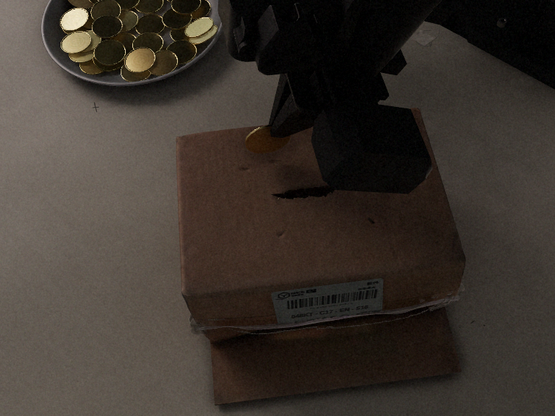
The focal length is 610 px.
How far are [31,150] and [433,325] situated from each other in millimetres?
409

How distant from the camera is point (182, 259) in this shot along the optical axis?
1.369 feet

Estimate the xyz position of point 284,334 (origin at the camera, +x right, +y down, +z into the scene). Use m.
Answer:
(0.006, 0.102, 0.495)

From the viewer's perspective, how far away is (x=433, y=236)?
1.391 ft

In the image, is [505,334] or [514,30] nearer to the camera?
[505,334]

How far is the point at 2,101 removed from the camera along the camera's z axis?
62.7 cm

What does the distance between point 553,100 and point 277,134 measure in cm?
33.8

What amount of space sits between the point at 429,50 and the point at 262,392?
0.40 m

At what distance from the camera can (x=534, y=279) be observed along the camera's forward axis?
51.8cm

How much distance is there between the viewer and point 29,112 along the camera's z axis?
0.62m

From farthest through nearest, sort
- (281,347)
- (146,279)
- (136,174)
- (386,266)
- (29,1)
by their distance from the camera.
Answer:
1. (29,1)
2. (136,174)
3. (146,279)
4. (281,347)
5. (386,266)

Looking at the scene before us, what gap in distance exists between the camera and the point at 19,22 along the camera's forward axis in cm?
68.3

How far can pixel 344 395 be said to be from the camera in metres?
0.47

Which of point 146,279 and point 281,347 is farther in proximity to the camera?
point 146,279

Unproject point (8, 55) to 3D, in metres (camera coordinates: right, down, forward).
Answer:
(-0.292, -0.166, 0.658)

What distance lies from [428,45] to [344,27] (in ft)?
1.22

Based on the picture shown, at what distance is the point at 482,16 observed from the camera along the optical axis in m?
0.64

